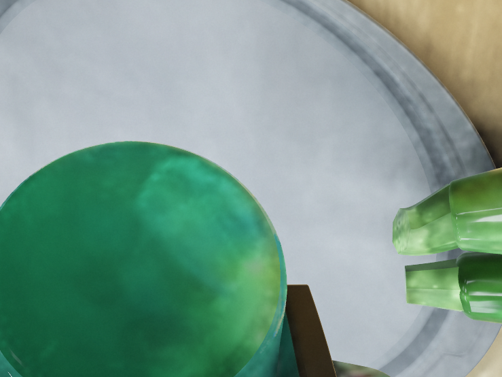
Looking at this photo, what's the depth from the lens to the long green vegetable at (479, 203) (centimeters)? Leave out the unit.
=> 29.8
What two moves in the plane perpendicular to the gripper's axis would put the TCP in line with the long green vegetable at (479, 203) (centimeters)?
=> 13.1 right, 2.9 down
